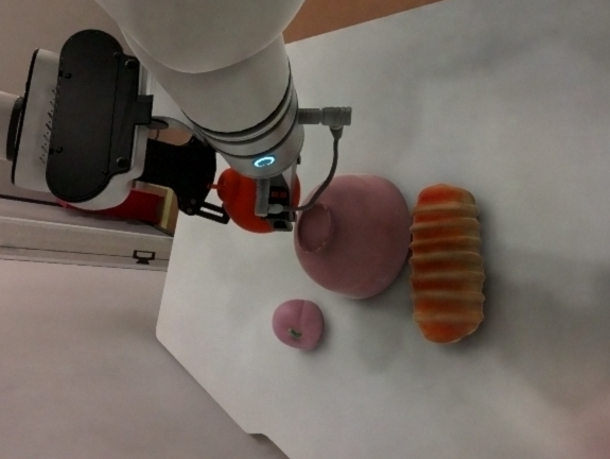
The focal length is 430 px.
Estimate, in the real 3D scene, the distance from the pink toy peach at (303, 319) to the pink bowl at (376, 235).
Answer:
152 mm
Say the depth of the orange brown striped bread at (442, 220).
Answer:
390 mm
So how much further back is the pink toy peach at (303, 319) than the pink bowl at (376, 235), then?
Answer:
84 mm
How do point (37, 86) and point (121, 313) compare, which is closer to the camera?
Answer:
Point (37, 86)
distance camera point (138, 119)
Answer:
229 mm
